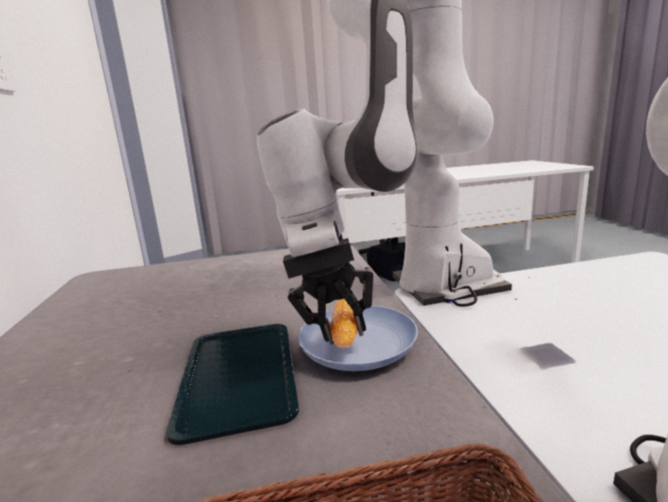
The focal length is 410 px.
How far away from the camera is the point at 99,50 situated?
1554 mm

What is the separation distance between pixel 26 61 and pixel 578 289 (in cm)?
139.6

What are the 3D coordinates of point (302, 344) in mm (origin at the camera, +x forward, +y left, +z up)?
(659, 49, -150)

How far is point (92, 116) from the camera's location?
55.99 inches

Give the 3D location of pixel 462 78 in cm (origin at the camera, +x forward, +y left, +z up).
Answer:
(70.0, -22.8, 30.5)

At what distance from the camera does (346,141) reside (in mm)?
520

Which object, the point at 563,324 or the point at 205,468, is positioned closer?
the point at 205,468

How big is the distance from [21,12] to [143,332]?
2.922 ft

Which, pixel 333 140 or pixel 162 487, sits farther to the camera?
pixel 333 140

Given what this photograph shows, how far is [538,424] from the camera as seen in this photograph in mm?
471

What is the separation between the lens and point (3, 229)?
88.2cm

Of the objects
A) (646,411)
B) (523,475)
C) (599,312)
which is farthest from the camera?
(599,312)

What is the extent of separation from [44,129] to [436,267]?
41.44 inches

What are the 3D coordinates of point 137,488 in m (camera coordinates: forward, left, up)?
(0.447, 0.206, -0.251)

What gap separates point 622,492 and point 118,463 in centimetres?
53.3

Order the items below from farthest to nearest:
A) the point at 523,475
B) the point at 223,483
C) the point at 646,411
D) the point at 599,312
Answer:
the point at 599,312
the point at 646,411
the point at 223,483
the point at 523,475

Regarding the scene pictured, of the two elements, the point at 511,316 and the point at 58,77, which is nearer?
the point at 511,316

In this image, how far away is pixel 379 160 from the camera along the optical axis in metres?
0.491

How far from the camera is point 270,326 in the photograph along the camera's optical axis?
0.761 m

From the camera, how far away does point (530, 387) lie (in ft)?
1.755

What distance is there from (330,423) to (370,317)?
0.885 feet

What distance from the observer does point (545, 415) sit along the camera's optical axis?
1.587ft

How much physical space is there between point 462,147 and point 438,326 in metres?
0.320
